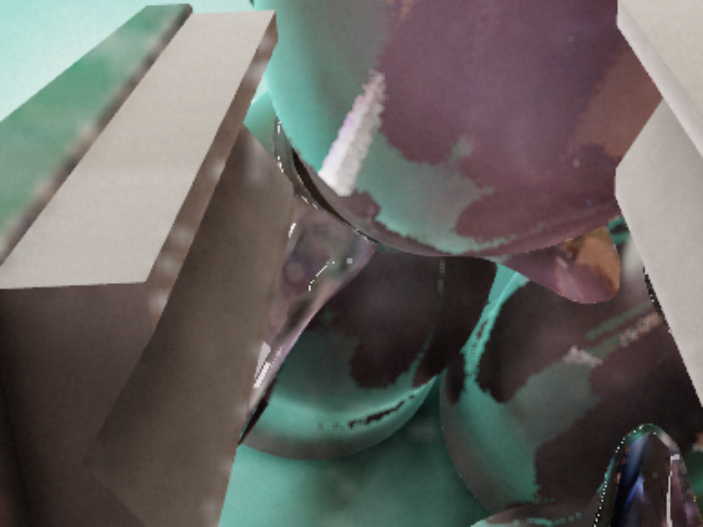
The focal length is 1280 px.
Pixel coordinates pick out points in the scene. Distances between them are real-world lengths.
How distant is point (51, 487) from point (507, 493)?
1.692ft

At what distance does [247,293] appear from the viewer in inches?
3.83

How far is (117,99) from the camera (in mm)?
89

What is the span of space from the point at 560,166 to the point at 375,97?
37 millimetres

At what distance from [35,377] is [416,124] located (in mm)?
184

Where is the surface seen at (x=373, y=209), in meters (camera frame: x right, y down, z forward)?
(0.005, -0.012, 0.296)

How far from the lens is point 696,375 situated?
8.5 centimetres

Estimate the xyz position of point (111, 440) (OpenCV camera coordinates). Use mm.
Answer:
(-13, 9, 69)

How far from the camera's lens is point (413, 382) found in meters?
0.496

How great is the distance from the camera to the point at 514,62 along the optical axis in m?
0.217

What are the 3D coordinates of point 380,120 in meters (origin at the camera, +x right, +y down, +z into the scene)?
(0.006, -0.028, 0.249)

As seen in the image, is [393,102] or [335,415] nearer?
[393,102]

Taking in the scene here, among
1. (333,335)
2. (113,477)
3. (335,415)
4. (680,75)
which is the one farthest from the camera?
(335,415)

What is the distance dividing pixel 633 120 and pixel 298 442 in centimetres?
36.2

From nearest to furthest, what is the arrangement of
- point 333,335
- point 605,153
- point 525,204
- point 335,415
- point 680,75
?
point 680,75, point 605,153, point 525,204, point 333,335, point 335,415

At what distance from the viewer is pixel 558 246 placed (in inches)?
13.25

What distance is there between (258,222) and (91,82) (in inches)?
0.82

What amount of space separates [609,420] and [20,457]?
41.2cm

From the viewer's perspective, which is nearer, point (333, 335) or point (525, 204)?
point (525, 204)

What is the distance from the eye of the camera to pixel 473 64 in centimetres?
22.1

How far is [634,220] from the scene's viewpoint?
11.0 centimetres

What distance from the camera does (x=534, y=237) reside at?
28.6cm
